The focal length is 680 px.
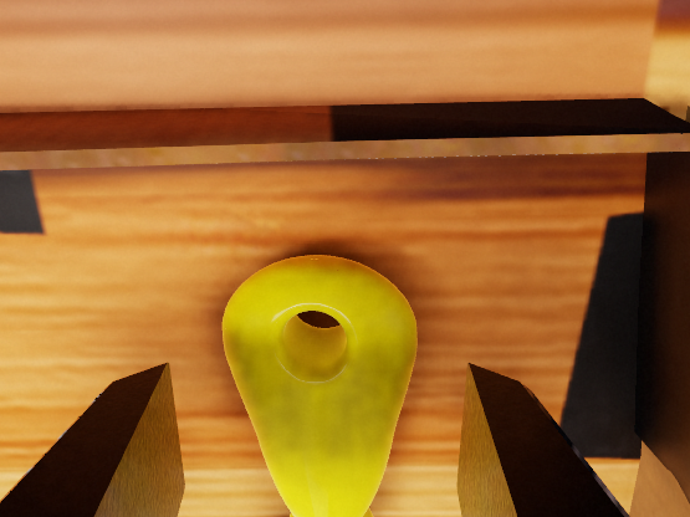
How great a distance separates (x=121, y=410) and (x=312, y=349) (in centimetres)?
3.3

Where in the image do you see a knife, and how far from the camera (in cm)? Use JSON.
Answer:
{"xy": [359, 387], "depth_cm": 10.9}

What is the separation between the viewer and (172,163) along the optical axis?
8.9 centimetres

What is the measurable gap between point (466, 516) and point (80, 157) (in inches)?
3.02

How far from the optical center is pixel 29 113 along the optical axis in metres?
0.11

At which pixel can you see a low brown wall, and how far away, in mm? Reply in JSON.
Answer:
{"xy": [10, 142], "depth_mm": 91}

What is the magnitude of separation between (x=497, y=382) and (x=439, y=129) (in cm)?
3.7

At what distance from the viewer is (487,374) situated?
10.1cm

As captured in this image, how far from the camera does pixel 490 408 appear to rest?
9.3cm

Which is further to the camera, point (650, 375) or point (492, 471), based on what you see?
point (650, 375)

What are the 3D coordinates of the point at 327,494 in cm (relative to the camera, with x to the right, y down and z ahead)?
(-0.3, 4.1, 11.8)

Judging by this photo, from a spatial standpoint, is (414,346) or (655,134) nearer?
(655,134)

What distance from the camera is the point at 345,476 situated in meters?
0.12

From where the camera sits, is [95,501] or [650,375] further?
[650,375]

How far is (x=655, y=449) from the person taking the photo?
12.3 centimetres

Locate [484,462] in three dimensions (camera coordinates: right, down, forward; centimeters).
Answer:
(1.9, 2.8, 9.2)

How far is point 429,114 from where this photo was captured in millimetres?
98

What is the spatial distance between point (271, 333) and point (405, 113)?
1.54 inches

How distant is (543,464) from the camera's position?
0.269 feet
